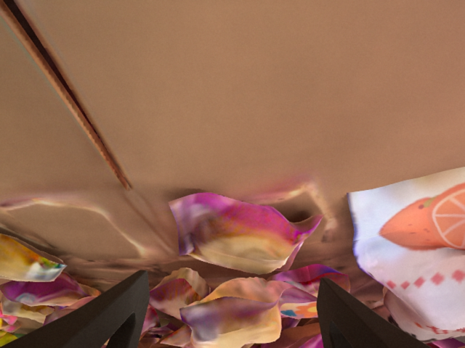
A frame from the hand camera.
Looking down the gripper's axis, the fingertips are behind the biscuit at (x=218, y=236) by 0.7 centimeters.
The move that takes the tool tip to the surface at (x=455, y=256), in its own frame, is 9.0 centimeters right, 0.7 centimeters up and 1.2 centimeters forward.
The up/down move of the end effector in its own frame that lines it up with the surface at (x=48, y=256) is 1.8 centimeters down.
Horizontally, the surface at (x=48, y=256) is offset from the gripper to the left.
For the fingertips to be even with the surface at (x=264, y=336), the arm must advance 0.6 centimeters.
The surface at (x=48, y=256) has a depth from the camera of 15.4 centimeters.
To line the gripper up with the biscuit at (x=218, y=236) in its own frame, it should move 0.6 centimeters left and 1.7 centimeters up.
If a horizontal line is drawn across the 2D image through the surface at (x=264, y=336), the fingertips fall above it.
